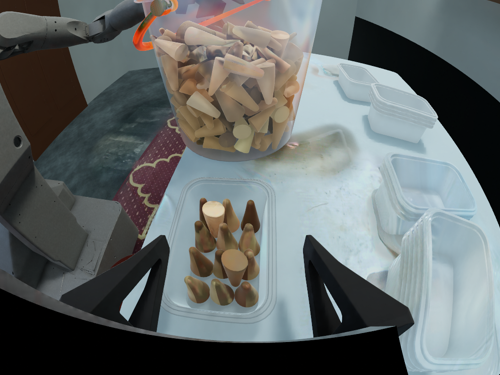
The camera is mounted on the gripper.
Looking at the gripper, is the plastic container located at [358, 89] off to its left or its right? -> right
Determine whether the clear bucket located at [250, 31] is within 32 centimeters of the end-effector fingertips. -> Yes.
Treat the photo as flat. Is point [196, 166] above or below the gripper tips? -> Above.
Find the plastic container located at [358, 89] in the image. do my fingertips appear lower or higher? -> Lower.
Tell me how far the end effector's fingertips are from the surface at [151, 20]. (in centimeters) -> 16.8
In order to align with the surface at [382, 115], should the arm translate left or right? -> right
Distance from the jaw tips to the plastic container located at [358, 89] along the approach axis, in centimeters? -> 30.0
